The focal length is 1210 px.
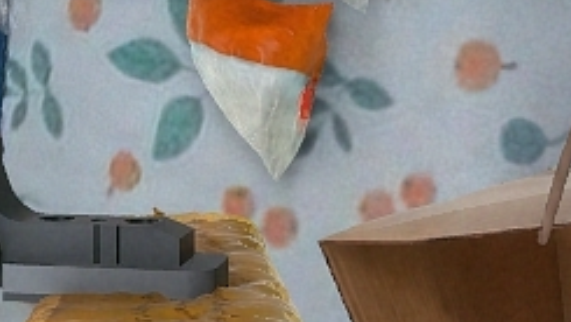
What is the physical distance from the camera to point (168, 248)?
210 mm

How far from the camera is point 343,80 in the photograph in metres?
0.626

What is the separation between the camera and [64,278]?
8.21 inches

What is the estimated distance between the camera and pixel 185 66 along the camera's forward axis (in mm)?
667

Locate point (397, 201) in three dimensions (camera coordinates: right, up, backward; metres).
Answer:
(0.056, -0.021, -0.616)

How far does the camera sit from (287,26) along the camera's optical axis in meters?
0.601

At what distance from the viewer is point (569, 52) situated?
22.60 inches

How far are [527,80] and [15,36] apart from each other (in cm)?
30.8

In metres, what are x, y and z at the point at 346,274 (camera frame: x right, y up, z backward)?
(0.018, -0.034, -0.363)

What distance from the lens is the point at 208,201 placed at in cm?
66.7

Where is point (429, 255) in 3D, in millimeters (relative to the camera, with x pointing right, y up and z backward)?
(50, -33, -424)

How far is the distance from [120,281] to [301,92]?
1.350ft

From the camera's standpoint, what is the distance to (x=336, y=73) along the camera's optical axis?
2.058 ft

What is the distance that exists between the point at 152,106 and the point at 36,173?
9.4 cm

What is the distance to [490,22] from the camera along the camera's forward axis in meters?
0.590
